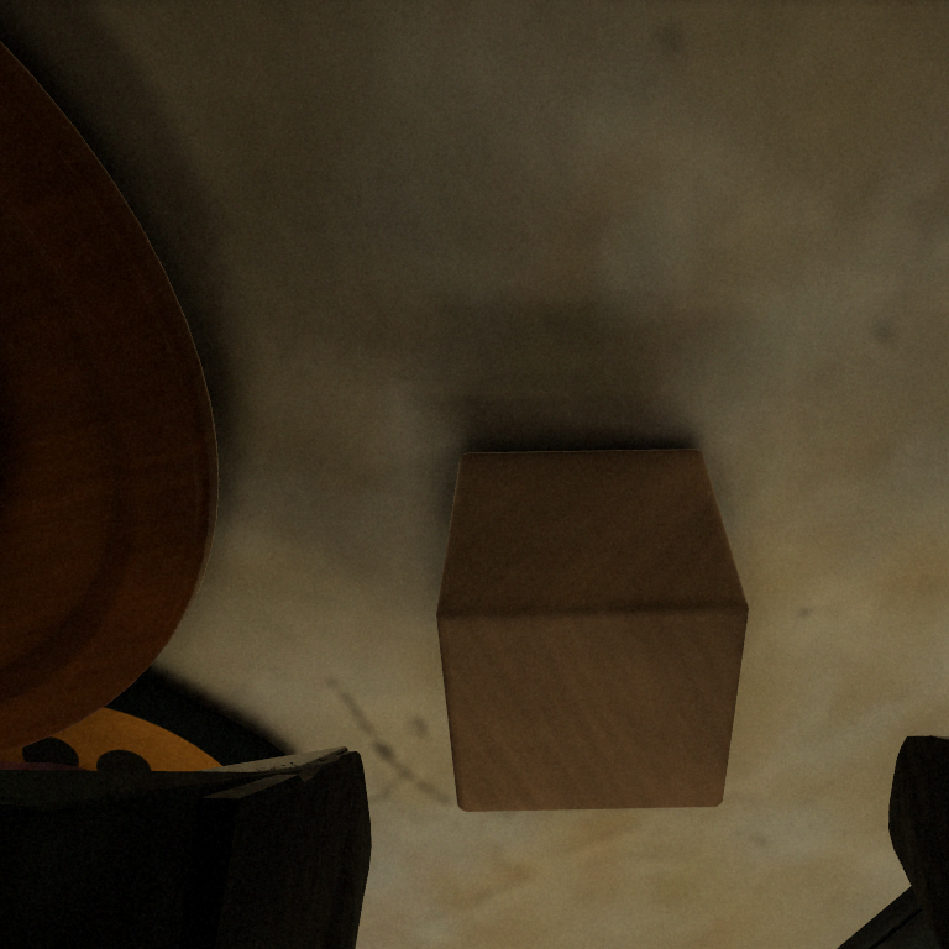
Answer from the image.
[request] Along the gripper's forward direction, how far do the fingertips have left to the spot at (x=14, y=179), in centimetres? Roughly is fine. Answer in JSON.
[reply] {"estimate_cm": 1}
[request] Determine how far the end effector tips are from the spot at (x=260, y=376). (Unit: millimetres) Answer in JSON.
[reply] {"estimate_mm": 57}
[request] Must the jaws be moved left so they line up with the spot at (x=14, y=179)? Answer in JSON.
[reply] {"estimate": true}
